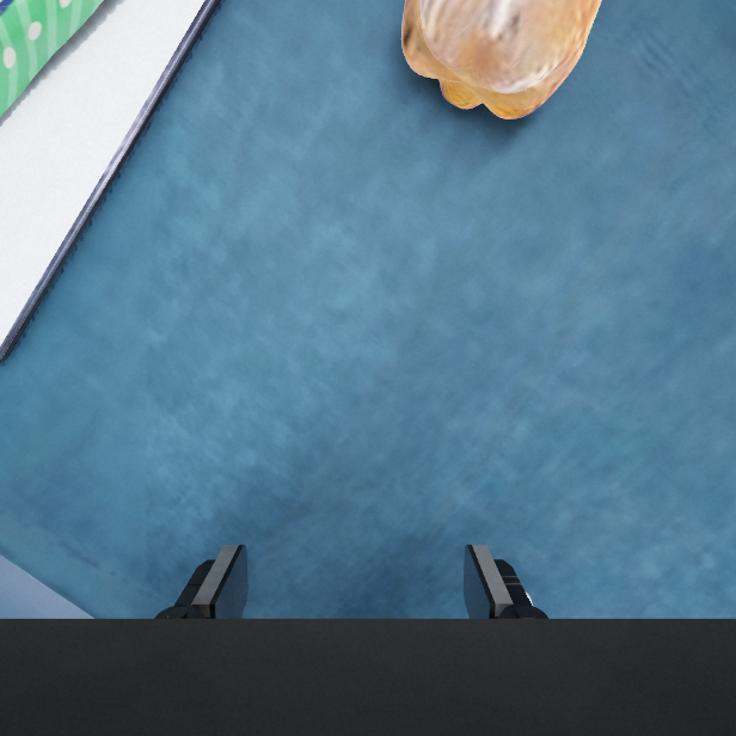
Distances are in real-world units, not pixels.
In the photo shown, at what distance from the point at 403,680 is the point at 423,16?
196mm

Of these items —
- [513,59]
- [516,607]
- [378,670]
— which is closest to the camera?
[378,670]

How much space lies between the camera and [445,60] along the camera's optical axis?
0.18 metres

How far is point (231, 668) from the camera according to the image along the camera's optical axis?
30 mm

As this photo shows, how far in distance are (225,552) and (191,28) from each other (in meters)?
0.20

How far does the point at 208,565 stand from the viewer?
17.4cm

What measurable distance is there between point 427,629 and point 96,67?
10.15 inches

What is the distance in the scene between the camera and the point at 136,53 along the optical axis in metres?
0.22

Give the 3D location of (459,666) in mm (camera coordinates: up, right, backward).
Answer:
(-17, 5, -30)

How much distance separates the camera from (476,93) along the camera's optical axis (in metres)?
0.20

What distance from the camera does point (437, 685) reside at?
2.9 cm

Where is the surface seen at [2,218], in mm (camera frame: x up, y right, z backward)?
(64, -156, -229)

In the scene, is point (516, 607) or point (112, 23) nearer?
point (516, 607)

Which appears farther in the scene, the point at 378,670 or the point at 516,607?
the point at 516,607

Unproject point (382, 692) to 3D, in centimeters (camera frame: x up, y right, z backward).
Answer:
(-1.7, 0.1, -2.8)

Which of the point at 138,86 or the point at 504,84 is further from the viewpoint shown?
the point at 138,86

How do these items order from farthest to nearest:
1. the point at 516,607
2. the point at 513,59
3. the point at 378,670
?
the point at 513,59, the point at 516,607, the point at 378,670

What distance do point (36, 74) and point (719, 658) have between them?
28.0cm

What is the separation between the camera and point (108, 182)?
227mm

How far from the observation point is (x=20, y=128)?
0.729ft

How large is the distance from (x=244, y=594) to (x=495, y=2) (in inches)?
8.11

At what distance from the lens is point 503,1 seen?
163mm
